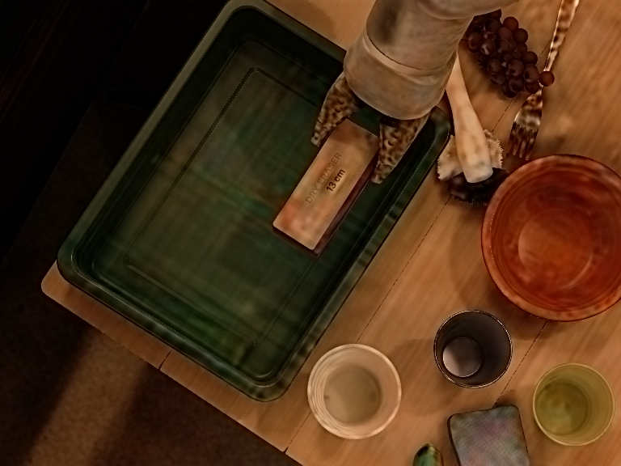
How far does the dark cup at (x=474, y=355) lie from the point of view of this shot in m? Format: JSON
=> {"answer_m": 1.78}
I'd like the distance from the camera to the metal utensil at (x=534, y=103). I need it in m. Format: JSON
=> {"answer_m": 1.82}
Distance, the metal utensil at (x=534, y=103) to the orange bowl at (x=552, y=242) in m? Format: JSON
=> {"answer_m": 0.15}
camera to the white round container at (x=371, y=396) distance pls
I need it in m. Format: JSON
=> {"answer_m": 1.77}
